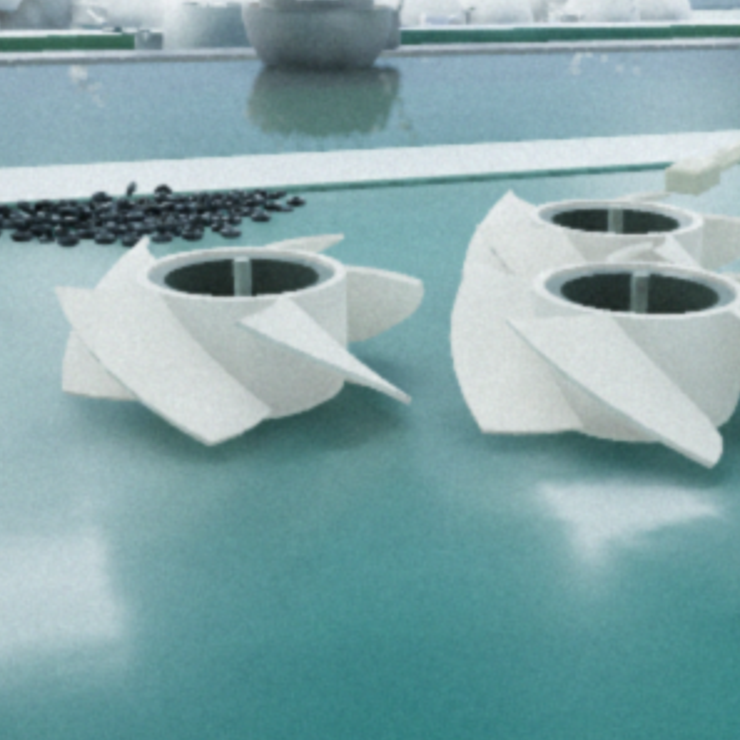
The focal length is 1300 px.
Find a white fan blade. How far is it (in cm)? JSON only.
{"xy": [133, 335], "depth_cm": 14.5}
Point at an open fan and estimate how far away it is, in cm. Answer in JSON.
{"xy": [335, 43], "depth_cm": 54.3}
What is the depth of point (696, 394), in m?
0.145
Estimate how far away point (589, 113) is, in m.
0.443
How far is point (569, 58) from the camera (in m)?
0.620
